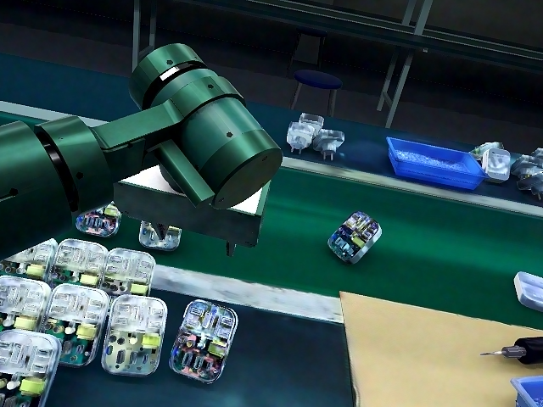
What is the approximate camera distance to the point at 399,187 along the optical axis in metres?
1.04

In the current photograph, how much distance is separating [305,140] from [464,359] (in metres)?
0.63

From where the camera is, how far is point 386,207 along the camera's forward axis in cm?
95.5

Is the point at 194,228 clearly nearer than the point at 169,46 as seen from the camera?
No

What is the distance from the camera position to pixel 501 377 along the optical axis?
58.9 cm

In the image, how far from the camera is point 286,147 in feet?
3.68

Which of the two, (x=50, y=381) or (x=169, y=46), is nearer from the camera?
(x=169, y=46)

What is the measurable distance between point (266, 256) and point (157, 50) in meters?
0.49

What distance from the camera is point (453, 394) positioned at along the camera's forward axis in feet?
1.81

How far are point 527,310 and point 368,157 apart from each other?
1.778ft

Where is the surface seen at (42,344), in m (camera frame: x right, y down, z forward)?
(-0.215, 0.133, 0.433)

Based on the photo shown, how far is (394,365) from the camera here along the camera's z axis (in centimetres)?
57.4

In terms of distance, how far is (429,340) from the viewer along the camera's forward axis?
0.62 meters

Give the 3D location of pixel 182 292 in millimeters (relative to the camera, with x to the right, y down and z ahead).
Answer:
(-119, 119, 622)

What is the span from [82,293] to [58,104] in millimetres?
751

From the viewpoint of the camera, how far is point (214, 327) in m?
0.51

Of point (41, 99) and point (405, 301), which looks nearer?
point (405, 301)
